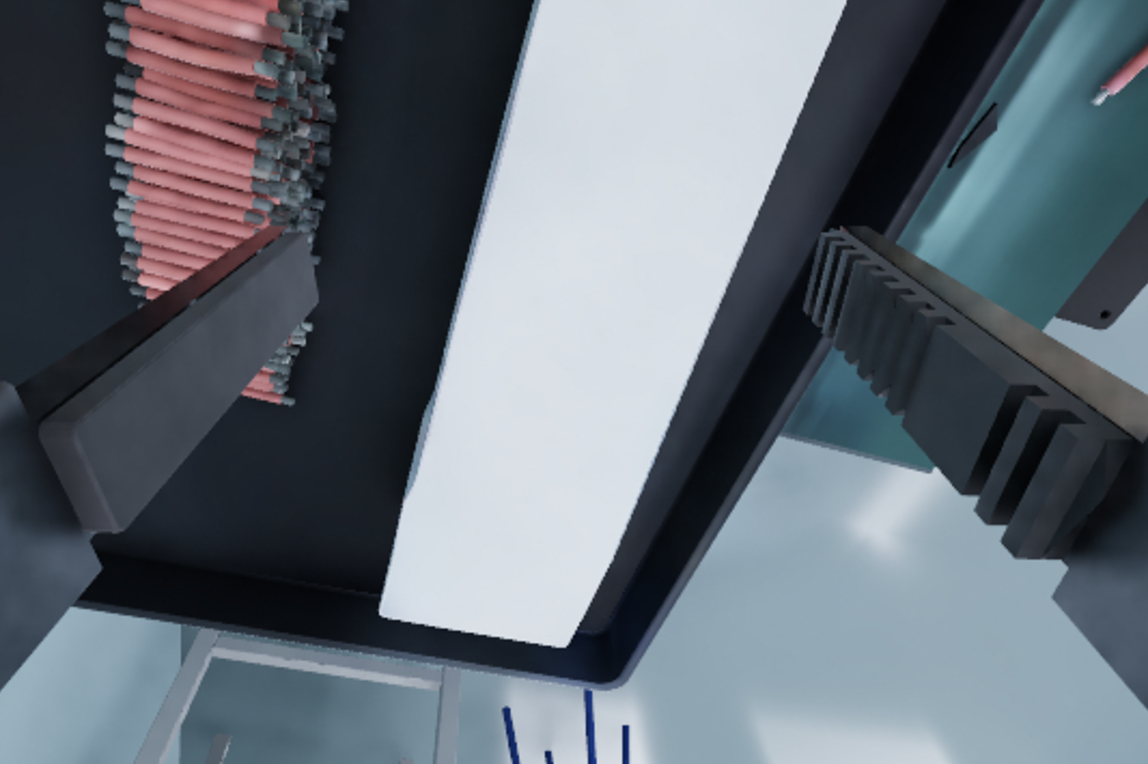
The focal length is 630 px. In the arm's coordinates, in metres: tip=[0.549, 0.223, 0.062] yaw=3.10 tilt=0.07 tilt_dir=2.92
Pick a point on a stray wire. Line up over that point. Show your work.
Stray wire: pixel (1127, 74)
Where the gripper would land: (539, 178)
Gap right in the picture ~ 0.210 m
Gap up in the picture ~ 0.012 m
Picture right, in the arm's axes = (cos(yaw), sin(yaw)) = (cos(3.10), sin(3.10)) = (-0.999, 0.042)
Picture up, in the arm's axes = (-sin(yaw), cos(yaw)) = (-0.042, -0.999)
Move = gap right * picture right + gap up * picture up = 0.210 * (-0.999, 0.042) + 0.012 * (-0.042, -0.999) = (-0.210, -0.003) m
New position = tip + move = (0.549, 0.223) + (-0.210, -0.003) = (0.339, 0.220) m
Distance to move = sqrt((-0.210)**2 + (-0.003)**2) = 0.210 m
Already lined up (within 0.02 m)? 0.210 >= 0.02, so no
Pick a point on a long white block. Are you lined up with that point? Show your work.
Long white block: pixel (505, 528)
Where the gripper would land: (539, 178)
Gap right in the picture ~ -0.010 m
Gap up in the picture ~ -0.112 m
Picture right, in the arm's axes = (cos(yaw), sin(yaw)) = (cos(3.10), sin(3.10)) = (-0.999, 0.042)
Picture up, in the arm's axes = (-sin(yaw), cos(yaw)) = (-0.042, -0.999)
Move = gap right * picture right + gap up * picture up = -0.010 * (-0.999, 0.042) + (-0.112) * (-0.042, -0.999) = (0.015, 0.111) m
New position = tip + move = (0.549, 0.223) + (0.015, 0.111) = (0.564, 0.334) m
Distance to move = sqrt(0.015**2 + 0.111**2) = 0.112 m
Lined up (within 0.02 m)? 0.112 >= 0.02, so no
